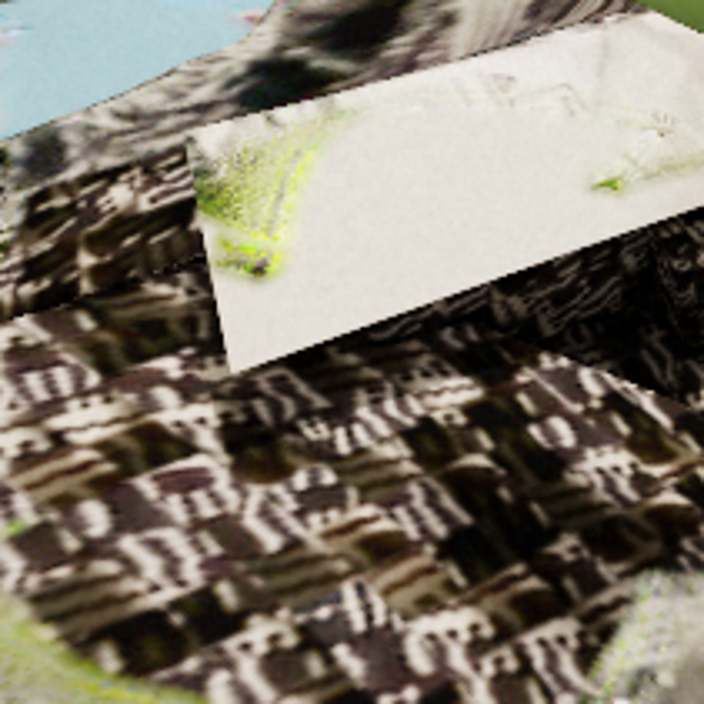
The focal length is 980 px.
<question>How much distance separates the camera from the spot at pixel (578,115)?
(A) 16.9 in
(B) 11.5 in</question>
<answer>(B)</answer>
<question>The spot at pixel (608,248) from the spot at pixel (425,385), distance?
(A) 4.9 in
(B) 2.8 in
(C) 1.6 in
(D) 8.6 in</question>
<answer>(B)</answer>
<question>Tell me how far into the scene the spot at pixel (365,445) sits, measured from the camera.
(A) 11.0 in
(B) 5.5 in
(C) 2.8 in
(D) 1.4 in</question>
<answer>(A)</answer>
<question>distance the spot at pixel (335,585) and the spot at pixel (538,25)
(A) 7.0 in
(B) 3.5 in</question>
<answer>(A)</answer>
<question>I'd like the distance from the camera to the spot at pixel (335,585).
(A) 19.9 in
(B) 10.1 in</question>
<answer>(B)</answer>
